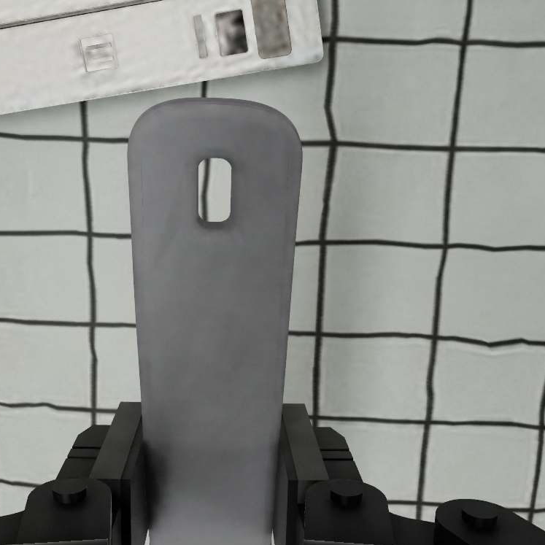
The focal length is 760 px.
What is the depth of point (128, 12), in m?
0.259
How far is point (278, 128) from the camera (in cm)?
10.3
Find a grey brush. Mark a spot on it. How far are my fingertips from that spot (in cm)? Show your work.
Where the fingertips would meet: pixel (211, 461), depth ≈ 15.0 cm
Grey brush: pixel (195, 435), depth ≈ 13.2 cm
Forward = object depth - fingertip depth = 13.2 - 15.0 = -1.8 cm
Right of the fingertips ≈ -0.2 cm
Down from the fingertips ≈ -0.9 cm
Total distance = √(forward² + right² + down²) = √((-1.8)² + (-0.2)² + (-0.9)²) = 2.0 cm
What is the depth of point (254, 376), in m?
0.125
